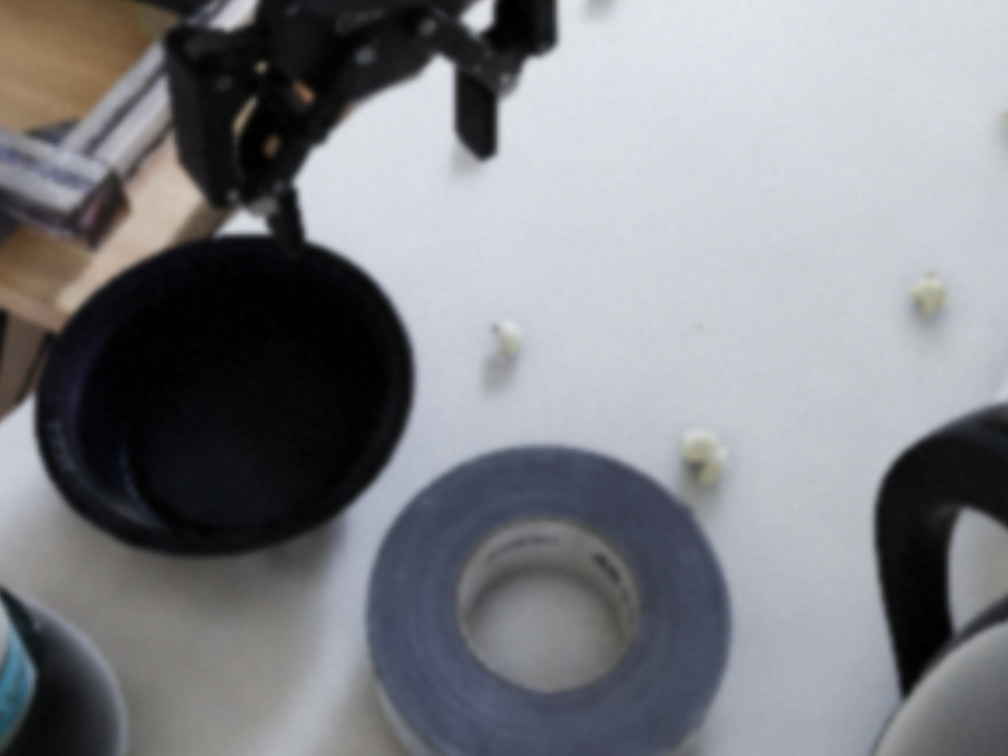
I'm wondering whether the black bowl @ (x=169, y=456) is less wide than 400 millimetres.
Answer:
yes
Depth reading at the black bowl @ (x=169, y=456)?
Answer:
578 millimetres
